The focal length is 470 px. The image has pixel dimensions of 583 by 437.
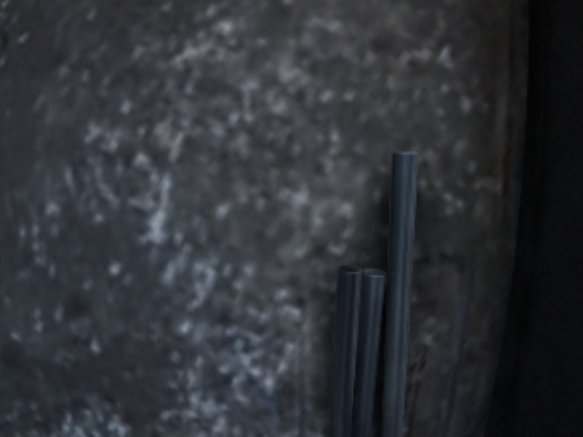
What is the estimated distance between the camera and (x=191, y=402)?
12.4cm

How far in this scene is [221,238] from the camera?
0.120 metres

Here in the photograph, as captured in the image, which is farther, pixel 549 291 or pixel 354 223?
pixel 354 223

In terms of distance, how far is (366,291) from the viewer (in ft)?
0.363

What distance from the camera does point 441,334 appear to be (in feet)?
0.404

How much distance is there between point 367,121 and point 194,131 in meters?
0.044

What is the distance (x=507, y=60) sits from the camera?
0.371ft

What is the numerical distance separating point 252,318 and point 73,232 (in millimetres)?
56

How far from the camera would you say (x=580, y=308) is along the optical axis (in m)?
0.083

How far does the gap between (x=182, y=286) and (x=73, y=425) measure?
61 millimetres

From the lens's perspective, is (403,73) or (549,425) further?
(403,73)

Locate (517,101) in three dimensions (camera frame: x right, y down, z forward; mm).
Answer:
(60, -34, 114)

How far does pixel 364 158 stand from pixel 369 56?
0.089ft

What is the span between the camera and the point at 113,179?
0.393 ft

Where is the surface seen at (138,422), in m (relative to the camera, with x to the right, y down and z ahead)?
(-0.048, 0.059, 0.126)

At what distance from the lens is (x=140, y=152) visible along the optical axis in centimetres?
11.9
